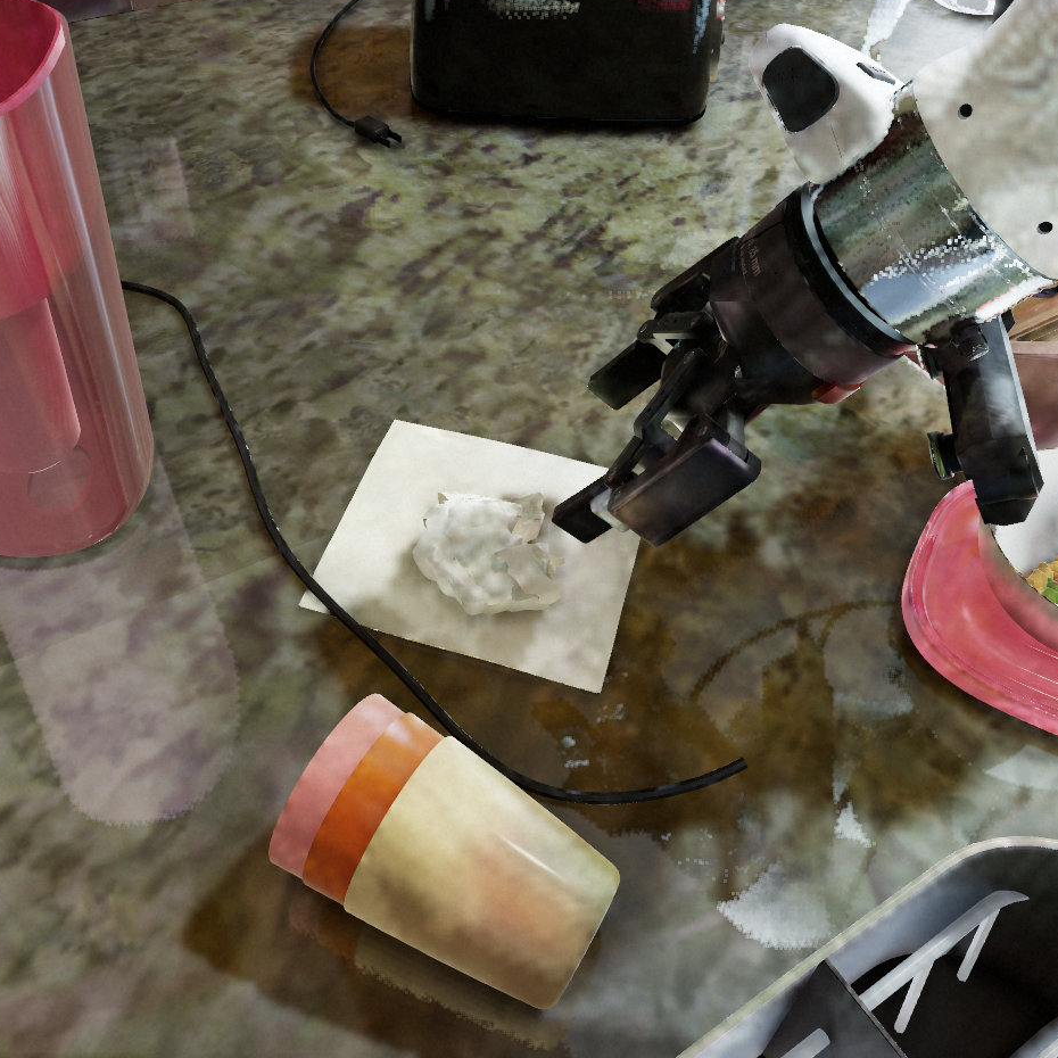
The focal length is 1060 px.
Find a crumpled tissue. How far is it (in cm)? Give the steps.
Location: (461, 526)
Edge pixels: (413, 552), (551, 554)
Span in the image = sqrt((551 - 413)**2 + (554 - 552)**2) = 138 px
Real span ~ 7.0 cm
Depth = focal length * real span / span in the image = 1060 * 7.0 / 138 = 53.8 cm
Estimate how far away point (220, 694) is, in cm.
49.9
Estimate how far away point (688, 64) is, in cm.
84.1
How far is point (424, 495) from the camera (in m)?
0.587
